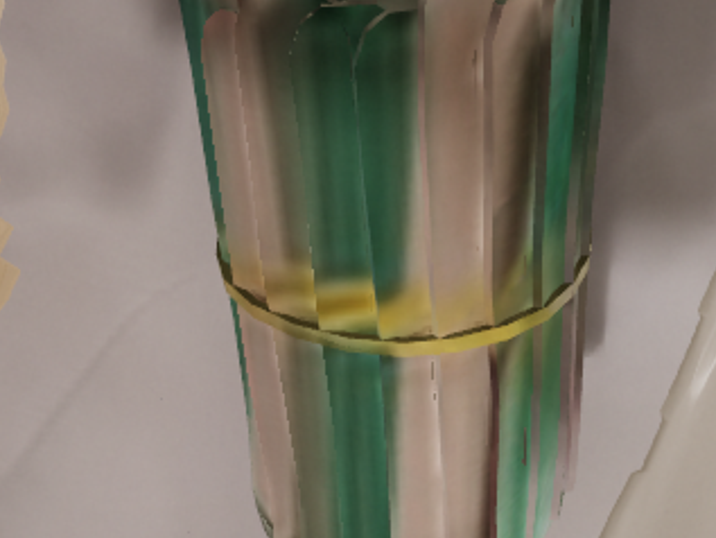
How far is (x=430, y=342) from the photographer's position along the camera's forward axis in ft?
0.56

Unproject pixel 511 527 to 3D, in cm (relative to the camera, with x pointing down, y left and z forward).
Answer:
(3.9, -2.3, 19.6)

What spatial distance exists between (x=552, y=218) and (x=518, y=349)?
2.0 centimetres

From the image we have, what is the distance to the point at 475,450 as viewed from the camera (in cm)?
18.4

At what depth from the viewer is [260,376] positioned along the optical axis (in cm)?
18.7

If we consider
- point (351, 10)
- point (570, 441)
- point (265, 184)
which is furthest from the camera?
point (570, 441)

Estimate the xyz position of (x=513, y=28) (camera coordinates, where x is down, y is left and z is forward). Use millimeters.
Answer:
(-28, -18, 147)

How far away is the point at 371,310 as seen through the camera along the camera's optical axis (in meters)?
0.17

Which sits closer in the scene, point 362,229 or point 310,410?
point 362,229

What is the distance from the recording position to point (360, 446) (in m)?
0.18

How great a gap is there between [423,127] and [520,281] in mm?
31

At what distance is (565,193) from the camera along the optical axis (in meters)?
0.17

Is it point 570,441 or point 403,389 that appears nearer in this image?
point 403,389

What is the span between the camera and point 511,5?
0.475ft

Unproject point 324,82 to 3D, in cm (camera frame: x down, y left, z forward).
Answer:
(-2.2, 0.4, 14.9)

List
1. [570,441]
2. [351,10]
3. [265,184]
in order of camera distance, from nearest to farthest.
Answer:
[351,10] < [265,184] < [570,441]

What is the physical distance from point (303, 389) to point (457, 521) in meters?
0.03

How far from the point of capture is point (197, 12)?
0.16 meters

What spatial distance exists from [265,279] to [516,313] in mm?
34

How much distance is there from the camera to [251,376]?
0.616 feet

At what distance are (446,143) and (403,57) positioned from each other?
0.52 inches

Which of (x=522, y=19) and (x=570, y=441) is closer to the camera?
(x=522, y=19)

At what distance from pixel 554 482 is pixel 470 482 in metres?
0.02
